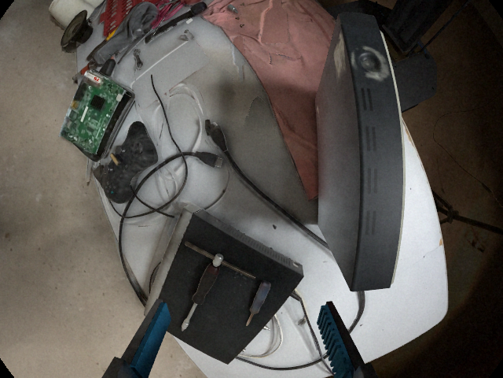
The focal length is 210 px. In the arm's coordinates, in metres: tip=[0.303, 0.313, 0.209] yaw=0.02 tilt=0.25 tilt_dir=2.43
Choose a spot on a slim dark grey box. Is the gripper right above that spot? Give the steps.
Slim dark grey box: at (364, 71)
Going straight down, the gripper lands at: (274, 227)
Offset right in the image ≈ 0.075 m
Offset up in the image ≈ 0.150 m
Image right, in the arm's axes = (cos(yaw), sin(yaw)) = (cos(0.02), sin(0.02)) = (1.000, 0.020)
Image up, in the arm's axes = (-sin(yaw), cos(yaw)) = (-0.020, 1.000)
Move = offset right × image right + offset up × image up = 0.075 × (1.000, 0.020) + 0.150 × (-0.020, 1.000) = (0.072, 0.151) m
Target = tip + move = (0.303, 0.313) + (0.072, 0.151) = (0.375, 0.464) m
Length of the move = √(0.072² + 0.151²) = 0.167 m
Lined up (within 0.02 m)? 0.167 ≥ 0.02, so no
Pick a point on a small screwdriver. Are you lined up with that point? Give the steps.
Small screwdriver: at (264, 284)
Going straight down, the gripper lands at: (274, 227)
Offset right in the image ≈ -0.006 m
Offset up in the image ≈ -0.067 m
Image right, in the arm's axes = (cos(yaw), sin(yaw)) = (cos(0.02), sin(0.02)) = (1.000, 0.020)
Image up, in the arm's axes = (-sin(yaw), cos(yaw)) = (-0.020, 1.000)
Move = offset right × image right + offset up × image up = -0.006 × (1.000, 0.020) + (-0.067) × (-0.020, 1.000) = (-0.005, -0.067) m
Target = tip + move = (0.303, 0.313) + (-0.005, -0.067) = (0.298, 0.246) m
Length of the move = √((-0.005)² + (-0.067)²) = 0.067 m
Lined up (within 0.02 m)? 0.067 ≥ 0.02, so no
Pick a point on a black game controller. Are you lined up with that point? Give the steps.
Black game controller: at (144, 150)
Going straight down, the gripper lands at: (274, 227)
Offset right in the image ≈ -0.212 m
Offset up in the image ≈ 0.127 m
Image right, in the arm's axes = (cos(yaw), sin(yaw)) = (cos(0.02), sin(0.02)) = (1.000, 0.020)
Image up, in the arm's axes = (-sin(yaw), cos(yaw)) = (-0.020, 1.000)
Move = offset right × image right + offset up × image up = -0.212 × (1.000, 0.020) + 0.127 × (-0.020, 1.000) = (-0.215, 0.123) m
Target = tip + move = (0.303, 0.313) + (-0.215, 0.123) = (0.088, 0.436) m
Length of the move = √((-0.215)² + 0.123²) = 0.248 m
Lined up (within 0.02 m)? 0.248 ≥ 0.02, so no
